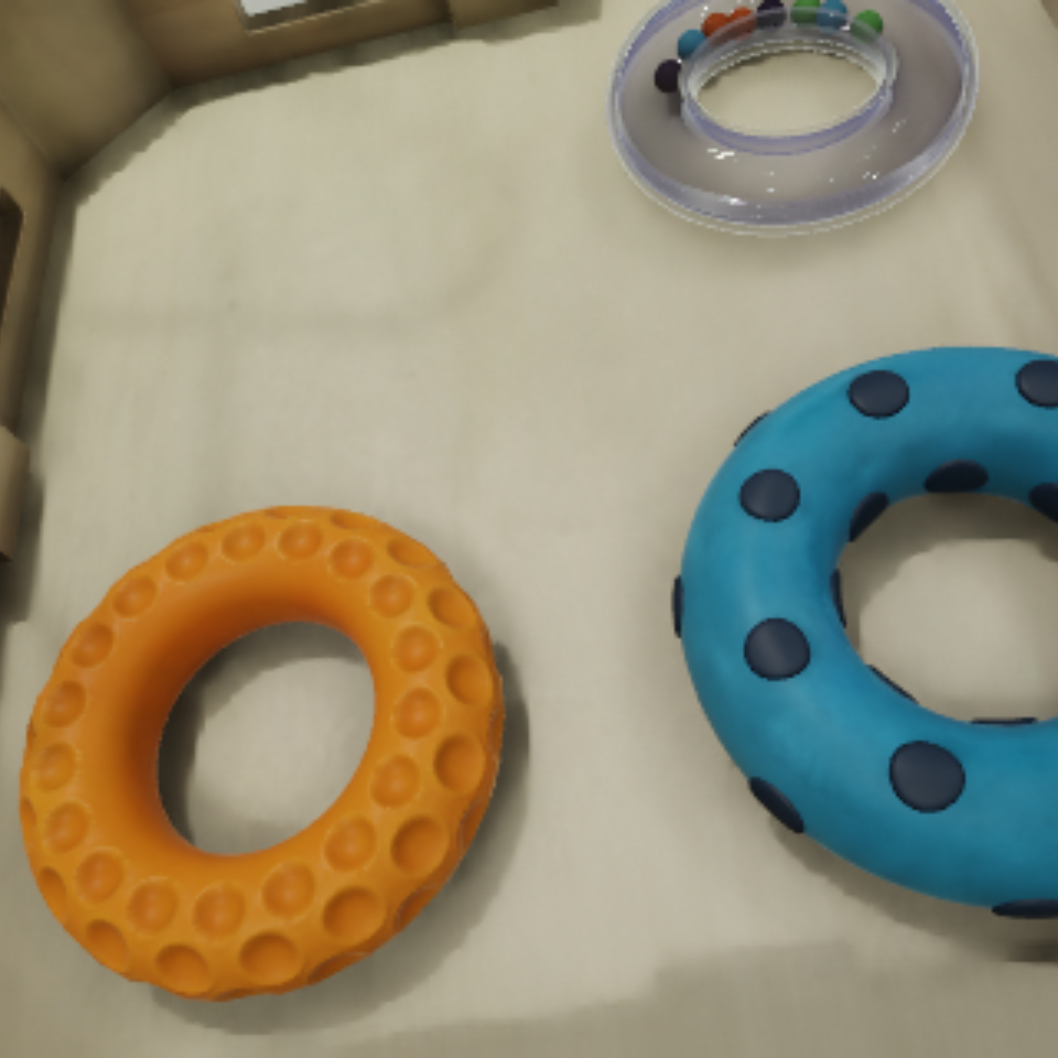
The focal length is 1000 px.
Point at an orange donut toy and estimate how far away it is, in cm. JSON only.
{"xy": [100, 821], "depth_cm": 16.5}
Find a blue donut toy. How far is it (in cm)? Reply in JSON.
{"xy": [957, 805], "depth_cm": 13.8}
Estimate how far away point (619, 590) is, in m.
0.193
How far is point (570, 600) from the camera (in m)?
0.193
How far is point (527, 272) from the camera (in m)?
0.236
